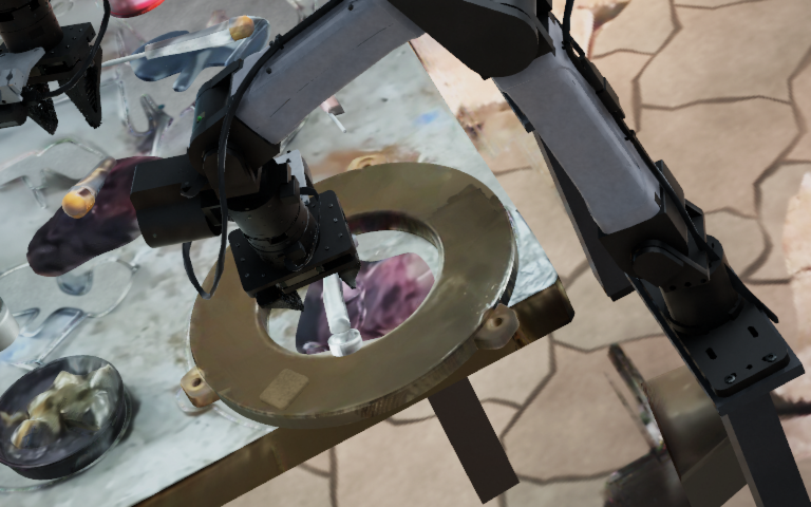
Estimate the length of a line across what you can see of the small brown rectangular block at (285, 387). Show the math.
Actual size ≈ 4.0 cm
Edges: (270, 405), (298, 374)
Size in pixels = √((298 - 270)² + (405 - 374)²) = 42 px
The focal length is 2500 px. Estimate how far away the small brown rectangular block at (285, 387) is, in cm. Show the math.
Distance from the camera = focal length × actual size / size in pixels = 2500 × 4.0 / 42 = 238.1 cm
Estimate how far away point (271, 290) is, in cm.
217.4
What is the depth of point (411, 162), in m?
2.438
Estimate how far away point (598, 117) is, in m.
1.999
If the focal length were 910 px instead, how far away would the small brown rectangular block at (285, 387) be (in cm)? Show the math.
Distance from the camera = focal length × actual size / size in pixels = 910 × 4.0 / 42 = 86.7 cm
